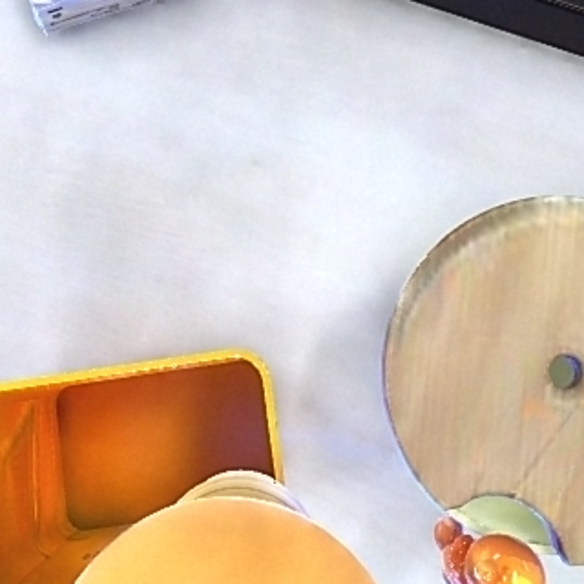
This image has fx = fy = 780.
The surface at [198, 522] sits 9.1 cm from the camera.
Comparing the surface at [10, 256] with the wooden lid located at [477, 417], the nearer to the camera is the wooden lid located at [477, 417].
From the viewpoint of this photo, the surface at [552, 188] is 31.7 cm away.
